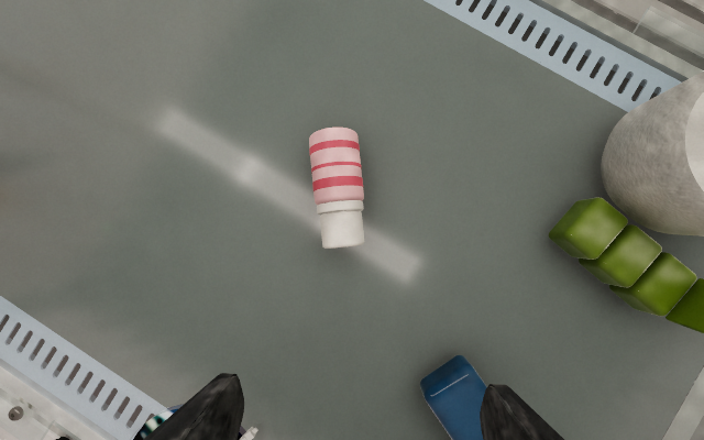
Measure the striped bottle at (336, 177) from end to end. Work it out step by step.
Actual size ≈ 7.2 cm
Edge pixels: (332, 127), (343, 247)
Apparent size = √((343 - 332)² + (247 - 127)²) = 121 px
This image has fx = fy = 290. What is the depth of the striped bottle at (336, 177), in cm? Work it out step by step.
Depth = focal length · actual size / apparent size = 290 · 7.2 / 121 = 17.3 cm
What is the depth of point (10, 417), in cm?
20.4
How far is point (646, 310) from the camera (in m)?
0.18
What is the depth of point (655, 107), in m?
0.16
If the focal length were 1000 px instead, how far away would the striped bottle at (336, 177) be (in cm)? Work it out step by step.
Depth = focal length · actual size / apparent size = 1000 · 7.2 / 121 = 59.5 cm
